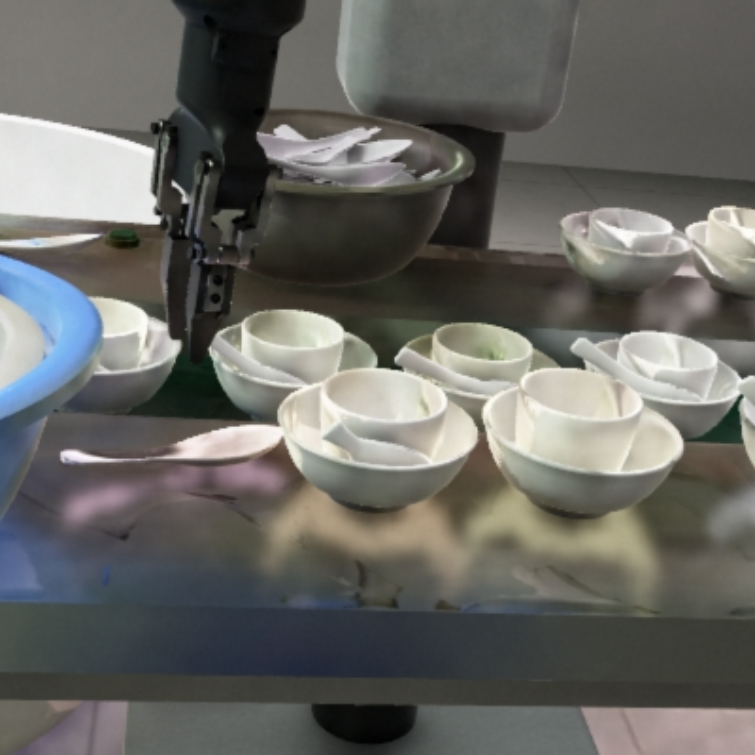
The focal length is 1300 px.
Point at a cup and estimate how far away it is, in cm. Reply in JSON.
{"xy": [684, 355], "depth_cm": 96.1}
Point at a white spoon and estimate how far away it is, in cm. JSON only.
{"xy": [229, 444], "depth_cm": 76.1}
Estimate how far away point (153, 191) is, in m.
0.714
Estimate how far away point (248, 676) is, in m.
0.668
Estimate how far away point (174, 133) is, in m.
0.695
